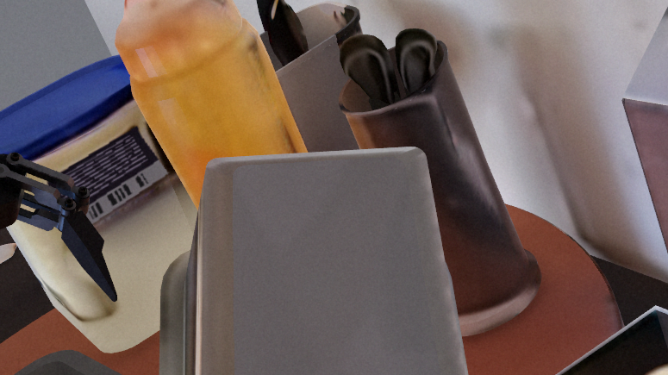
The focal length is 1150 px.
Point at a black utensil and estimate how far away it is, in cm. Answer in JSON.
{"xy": [274, 10], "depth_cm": 82.4}
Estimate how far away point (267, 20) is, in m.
0.835
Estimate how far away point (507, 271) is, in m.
0.722
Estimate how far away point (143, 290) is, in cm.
88.9
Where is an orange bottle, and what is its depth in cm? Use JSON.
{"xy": [204, 115], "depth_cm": 61.5}
